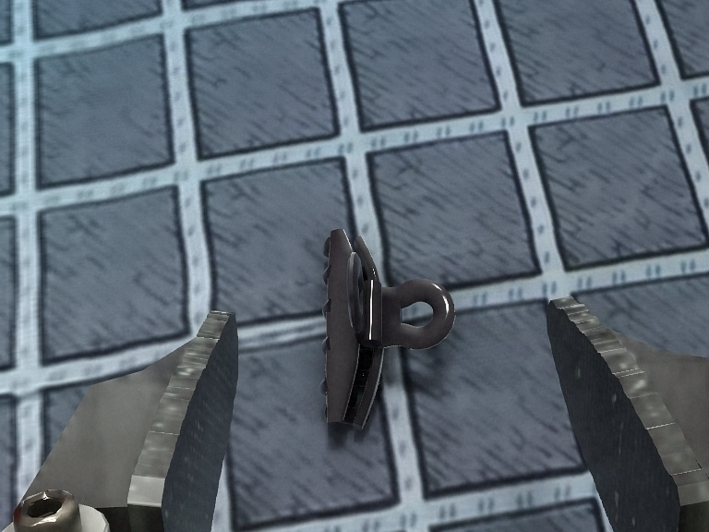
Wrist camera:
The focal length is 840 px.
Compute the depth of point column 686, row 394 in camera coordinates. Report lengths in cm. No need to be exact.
The depth is 10 cm.
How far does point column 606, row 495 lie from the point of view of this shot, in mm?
About 103 mm from the camera.
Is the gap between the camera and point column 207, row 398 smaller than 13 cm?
yes
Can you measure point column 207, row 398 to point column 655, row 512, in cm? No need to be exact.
Best guess: 5 cm.
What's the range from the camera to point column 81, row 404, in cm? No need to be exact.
10 cm, roughly.
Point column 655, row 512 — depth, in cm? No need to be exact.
It's roughly 9 cm from the lens.
